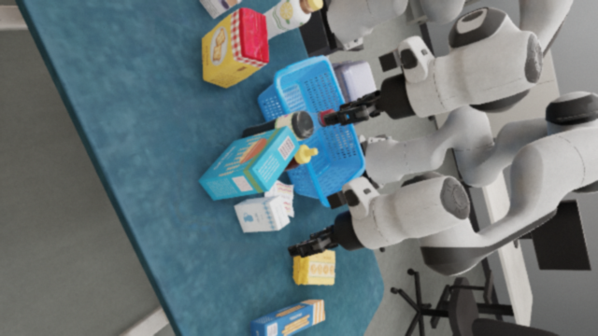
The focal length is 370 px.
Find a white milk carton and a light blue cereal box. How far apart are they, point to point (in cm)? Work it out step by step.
White milk carton: at (258, 217), depth ≈ 77.7 cm
Light blue cereal box: at (253, 160), depth ≈ 67.8 cm
Difference across the image ≈ 11.8 cm
Depth difference = 77.7 - 67.8 = 9.9 cm
Total distance = √(difference across the image² + depth difference²) = √(11.8² + 9.9²) = 15.4 cm
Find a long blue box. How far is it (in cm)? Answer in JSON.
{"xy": [311, 309], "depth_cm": 89.1}
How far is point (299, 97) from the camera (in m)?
1.051
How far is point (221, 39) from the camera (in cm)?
73.8
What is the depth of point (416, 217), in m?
0.572
